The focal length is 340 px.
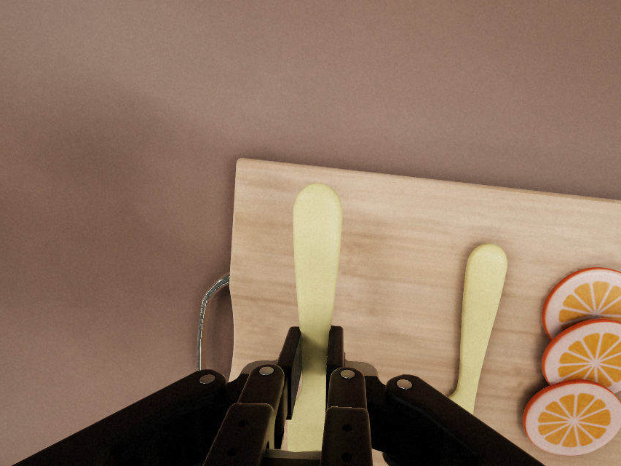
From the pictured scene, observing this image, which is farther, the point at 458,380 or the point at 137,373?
the point at 137,373

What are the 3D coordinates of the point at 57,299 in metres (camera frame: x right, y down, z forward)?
(-0.174, 0.046, 0.246)

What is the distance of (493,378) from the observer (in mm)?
200

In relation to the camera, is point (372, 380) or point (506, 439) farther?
point (372, 380)

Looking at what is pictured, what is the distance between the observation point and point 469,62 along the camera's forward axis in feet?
0.62

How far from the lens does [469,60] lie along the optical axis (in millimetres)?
189

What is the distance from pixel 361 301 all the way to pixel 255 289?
0.211ft

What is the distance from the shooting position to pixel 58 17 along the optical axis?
0.695ft

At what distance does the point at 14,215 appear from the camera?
0.780 feet

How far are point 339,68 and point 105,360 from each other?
25.4cm

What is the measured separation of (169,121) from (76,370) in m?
0.19

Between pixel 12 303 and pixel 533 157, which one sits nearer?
pixel 533 157

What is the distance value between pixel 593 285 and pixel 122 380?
1.025 feet

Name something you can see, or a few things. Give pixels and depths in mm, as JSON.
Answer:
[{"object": "toy knife", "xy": [483, 306], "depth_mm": 185}]

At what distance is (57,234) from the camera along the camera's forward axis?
237 millimetres

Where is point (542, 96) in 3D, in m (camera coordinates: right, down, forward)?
(0.136, -0.080, 0.188)

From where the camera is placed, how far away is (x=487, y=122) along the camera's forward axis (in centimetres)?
19.3

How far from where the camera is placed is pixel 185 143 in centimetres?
21.6
